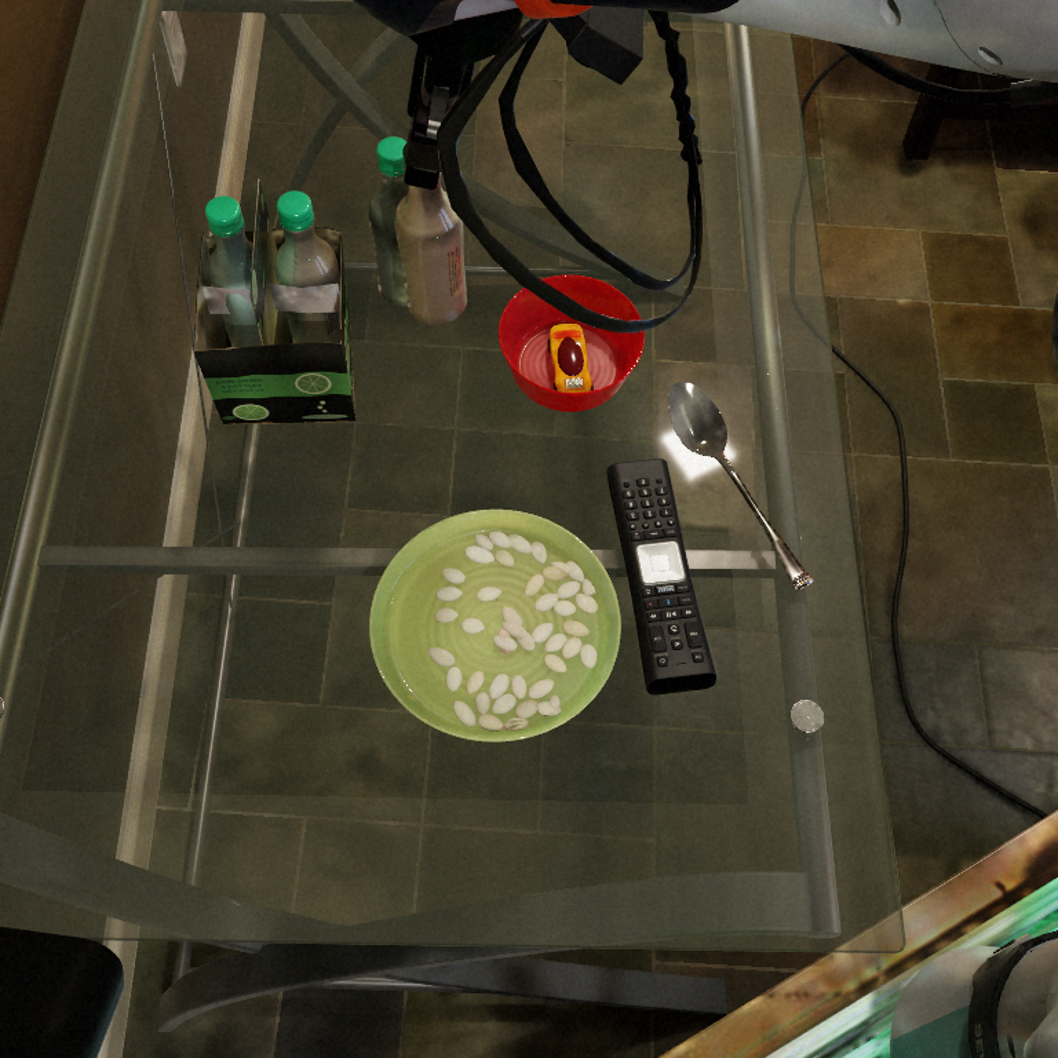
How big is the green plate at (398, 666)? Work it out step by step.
Actual size ≈ 18.7 cm
Opposite edges: (369, 625), (621, 625)
Apparent size = 621 − 369 = 252 px
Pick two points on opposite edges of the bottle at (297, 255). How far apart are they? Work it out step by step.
Actual size ≈ 4.6 cm
Opposite edges: (275, 255), (335, 255)
Apparent size = 335 − 275 = 60 px
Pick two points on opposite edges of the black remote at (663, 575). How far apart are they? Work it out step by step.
Actual size ≈ 4.7 cm
Opposite edges: (628, 582), (690, 570)
Apparent size = √((690 − 628)² + (582 − 570)²) = 63 px
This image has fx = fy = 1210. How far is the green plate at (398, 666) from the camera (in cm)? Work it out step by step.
Depth = focal length × actual size / apparent size = 1210 × 18.7 / 252 = 89.8 cm
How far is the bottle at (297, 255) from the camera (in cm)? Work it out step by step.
Depth = focal length × actual size / apparent size = 1210 × 4.6 / 60 = 92.8 cm
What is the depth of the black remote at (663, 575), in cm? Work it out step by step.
Depth = focal length × actual size / apparent size = 1210 × 4.7 / 63 = 90.3 cm
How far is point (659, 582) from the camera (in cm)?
90.9
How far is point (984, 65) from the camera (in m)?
0.365
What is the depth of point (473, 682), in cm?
88.9
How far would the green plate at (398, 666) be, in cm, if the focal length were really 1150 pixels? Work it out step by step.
Depth = focal length × actual size / apparent size = 1150 × 18.7 / 252 = 85.3 cm
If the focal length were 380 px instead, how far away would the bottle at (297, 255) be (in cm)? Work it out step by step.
Depth = focal length × actual size / apparent size = 380 × 4.6 / 60 = 29.1 cm
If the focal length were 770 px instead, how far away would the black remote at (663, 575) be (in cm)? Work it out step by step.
Depth = focal length × actual size / apparent size = 770 × 4.7 / 63 = 57.4 cm
